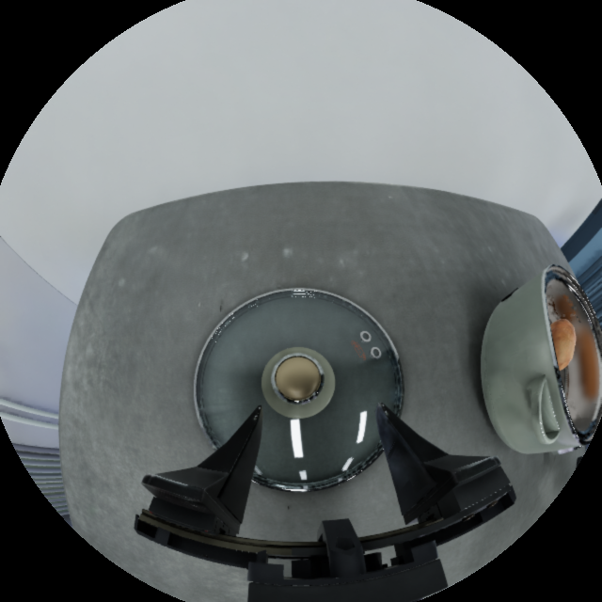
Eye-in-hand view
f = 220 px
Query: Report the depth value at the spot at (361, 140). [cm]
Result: roughly 33.5 cm
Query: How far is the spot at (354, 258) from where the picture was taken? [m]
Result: roughly 0.314 m
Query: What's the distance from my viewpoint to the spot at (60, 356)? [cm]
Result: roughly 56.0 cm
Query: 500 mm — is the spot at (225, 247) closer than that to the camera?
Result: yes
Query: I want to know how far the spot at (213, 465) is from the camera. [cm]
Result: roughly 7.4 cm
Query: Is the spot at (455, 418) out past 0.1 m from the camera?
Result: yes
